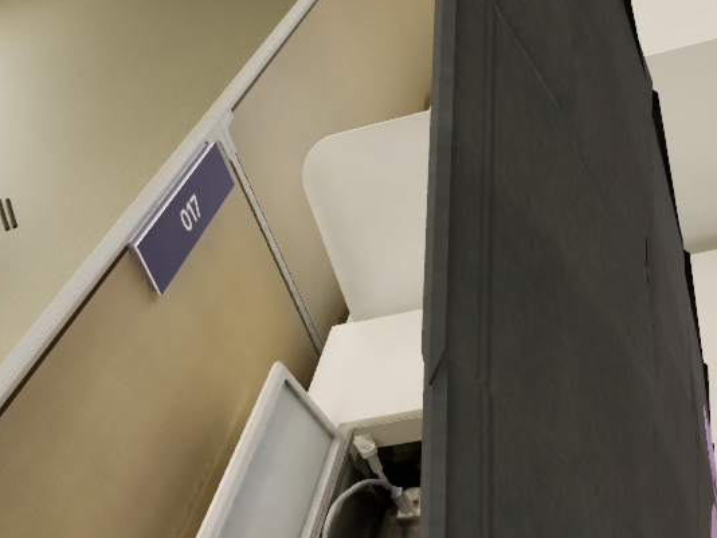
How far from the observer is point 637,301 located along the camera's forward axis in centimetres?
28.5

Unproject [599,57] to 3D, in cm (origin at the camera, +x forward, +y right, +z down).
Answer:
(27.6, 6.2, -5.4)

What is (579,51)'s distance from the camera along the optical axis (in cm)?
25.8

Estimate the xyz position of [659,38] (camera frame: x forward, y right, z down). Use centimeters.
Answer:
(182.6, 51.3, -39.1)

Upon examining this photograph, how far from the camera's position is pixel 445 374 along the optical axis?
163mm

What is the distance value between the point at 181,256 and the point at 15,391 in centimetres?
27.3

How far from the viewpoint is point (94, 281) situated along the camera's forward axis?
2.915 ft

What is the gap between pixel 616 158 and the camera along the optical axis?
11.12 inches

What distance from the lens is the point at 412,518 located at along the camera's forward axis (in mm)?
1043

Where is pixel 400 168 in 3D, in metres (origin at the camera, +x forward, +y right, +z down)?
(1.148, 0.046, -0.105)

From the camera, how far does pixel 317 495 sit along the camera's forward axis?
97.2 centimetres

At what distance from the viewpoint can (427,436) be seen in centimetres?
15.9

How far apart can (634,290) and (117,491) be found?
65.1 centimetres

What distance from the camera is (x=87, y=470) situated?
0.827m
